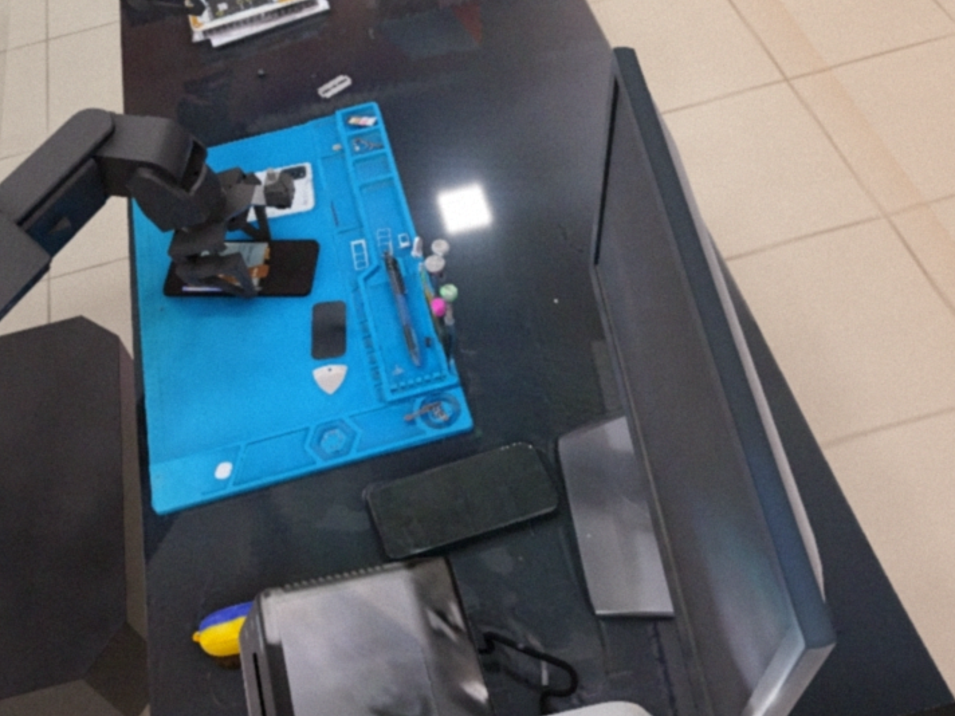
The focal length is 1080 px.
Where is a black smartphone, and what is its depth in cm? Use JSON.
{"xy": [405, 528], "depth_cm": 93.1}
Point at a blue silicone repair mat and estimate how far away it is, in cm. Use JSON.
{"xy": [226, 364], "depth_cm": 108.0}
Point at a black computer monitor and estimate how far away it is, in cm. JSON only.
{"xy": [686, 471], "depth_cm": 74.1}
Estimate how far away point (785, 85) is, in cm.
227.0
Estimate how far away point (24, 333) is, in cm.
180.8
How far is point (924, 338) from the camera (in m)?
1.837
